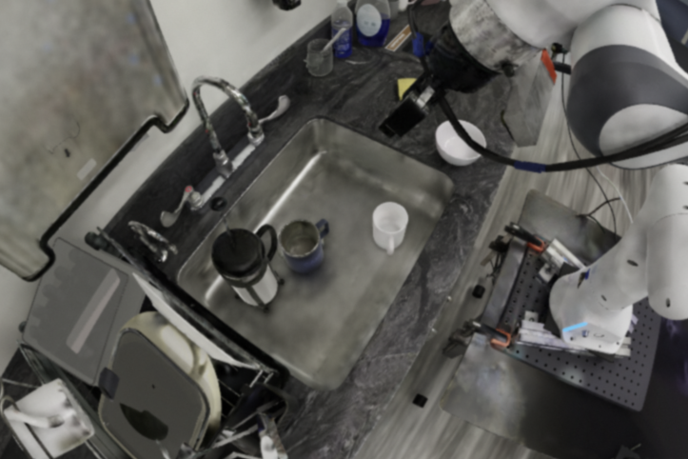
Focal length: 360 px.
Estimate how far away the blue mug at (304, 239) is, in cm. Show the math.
Physical size ~ 12.4 cm
Edge pixels: (304, 219), (304, 273)
Size in pixels = 273 - 219 = 54 px
Depth = focal length * physical size / size in pixels = 360 * 12.4 / 54 = 82.7 cm
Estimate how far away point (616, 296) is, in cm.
48.4
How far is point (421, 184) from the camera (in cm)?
87.8
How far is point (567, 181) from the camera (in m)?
1.834
